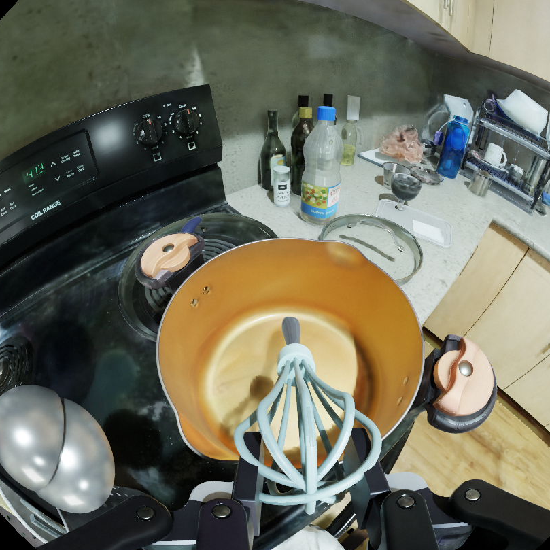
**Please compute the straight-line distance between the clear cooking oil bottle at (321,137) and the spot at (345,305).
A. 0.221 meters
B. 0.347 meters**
B. 0.347 meters

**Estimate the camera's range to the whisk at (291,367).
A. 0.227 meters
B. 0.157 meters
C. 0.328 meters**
B. 0.157 meters

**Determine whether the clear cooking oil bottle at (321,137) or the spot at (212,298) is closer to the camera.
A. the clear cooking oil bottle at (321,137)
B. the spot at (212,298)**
B. the spot at (212,298)

